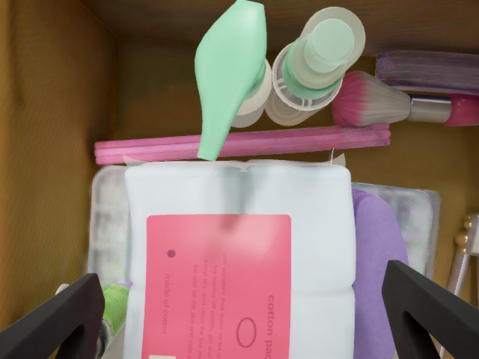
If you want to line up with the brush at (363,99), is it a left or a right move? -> Right
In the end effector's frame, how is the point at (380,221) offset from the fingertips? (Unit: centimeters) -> Right: 6.3cm, then down: 1.3cm, then forward: 4.9cm
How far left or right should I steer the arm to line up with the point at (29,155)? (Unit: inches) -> Left: 3.2in
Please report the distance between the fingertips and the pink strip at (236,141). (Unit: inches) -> 3.6in
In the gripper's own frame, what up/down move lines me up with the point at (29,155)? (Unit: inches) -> Up: 0.9in
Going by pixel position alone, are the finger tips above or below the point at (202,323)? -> Above
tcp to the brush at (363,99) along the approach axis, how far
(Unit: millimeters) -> 98mm
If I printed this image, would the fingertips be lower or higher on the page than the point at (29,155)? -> Lower
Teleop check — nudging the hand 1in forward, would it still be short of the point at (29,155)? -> Yes
